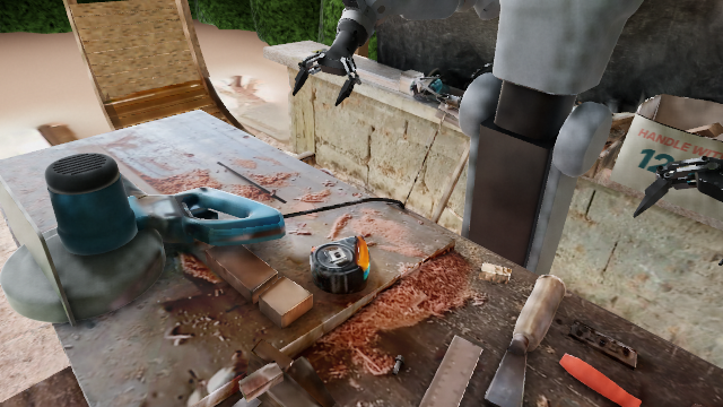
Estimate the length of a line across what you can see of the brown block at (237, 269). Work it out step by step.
True size ≈ 5.3 cm
Endpoints: (227, 282), (252, 252)
Size in pixels = √((252 - 227)² + (282 - 252)²) = 39 px
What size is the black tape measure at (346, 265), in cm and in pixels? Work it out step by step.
True size ≈ 8.4 cm
Endpoints: (310, 273), (370, 261)
Size in pixels = √((370 - 310)² + (273 - 261)²) = 61 px
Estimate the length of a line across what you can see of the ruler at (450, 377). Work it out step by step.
True size ≈ 3.7 cm
Endpoints: (437, 370), (466, 385)
Size in pixels = √((466 - 437)² + (385 - 370)²) = 33 px
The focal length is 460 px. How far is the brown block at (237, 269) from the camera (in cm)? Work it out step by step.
Depth = focal length · true size / size in pixels = 460 · 5.3 / 39 = 62.5 cm
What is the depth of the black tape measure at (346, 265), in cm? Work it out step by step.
Depth = focal length · true size / size in pixels = 460 · 8.4 / 61 = 63.3 cm
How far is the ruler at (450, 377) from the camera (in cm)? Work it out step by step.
Depth = focal length · true size / size in pixels = 460 · 3.7 / 33 = 51.6 cm
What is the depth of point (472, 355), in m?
0.57
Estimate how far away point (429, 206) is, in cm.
227.9
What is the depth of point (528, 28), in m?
0.80
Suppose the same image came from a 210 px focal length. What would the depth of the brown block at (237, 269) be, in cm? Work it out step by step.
Depth = focal length · true size / size in pixels = 210 · 5.3 / 39 = 28.5 cm
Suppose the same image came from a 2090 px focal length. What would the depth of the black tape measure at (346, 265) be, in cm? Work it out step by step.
Depth = focal length · true size / size in pixels = 2090 · 8.4 / 61 = 287.8 cm
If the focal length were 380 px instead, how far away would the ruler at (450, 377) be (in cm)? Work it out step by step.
Depth = focal length · true size / size in pixels = 380 · 3.7 / 33 = 42.6 cm
